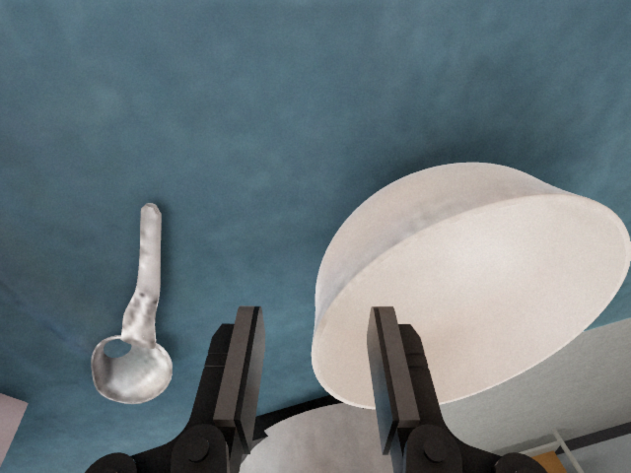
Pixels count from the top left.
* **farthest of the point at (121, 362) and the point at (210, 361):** point at (121, 362)
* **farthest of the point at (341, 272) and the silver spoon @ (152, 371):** silver spoon @ (152, 371)
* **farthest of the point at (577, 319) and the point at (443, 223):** point at (577, 319)
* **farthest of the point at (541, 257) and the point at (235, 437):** point at (541, 257)
